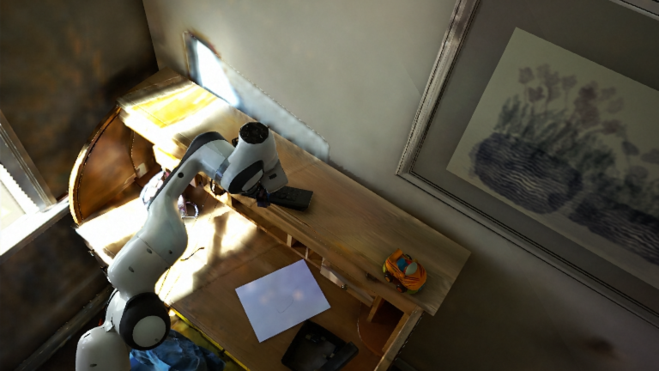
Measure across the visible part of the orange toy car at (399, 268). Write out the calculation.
Real span: about 12.4 cm
Endpoints: (387, 257), (422, 287)
Apparent span = sqrt((422 - 387)^2 + (287 - 257)^2) = 46 px
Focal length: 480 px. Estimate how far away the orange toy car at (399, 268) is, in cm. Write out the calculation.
Distance = focal length * real span / apparent span = 480 * 12.4 / 46 = 129.4 cm
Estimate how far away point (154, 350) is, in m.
1.574
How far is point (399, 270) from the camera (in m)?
1.301
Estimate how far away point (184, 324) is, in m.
1.897
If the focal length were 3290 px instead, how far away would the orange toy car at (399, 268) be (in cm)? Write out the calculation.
Distance = focal length * real span / apparent span = 3290 * 12.4 / 46 = 886.9 cm
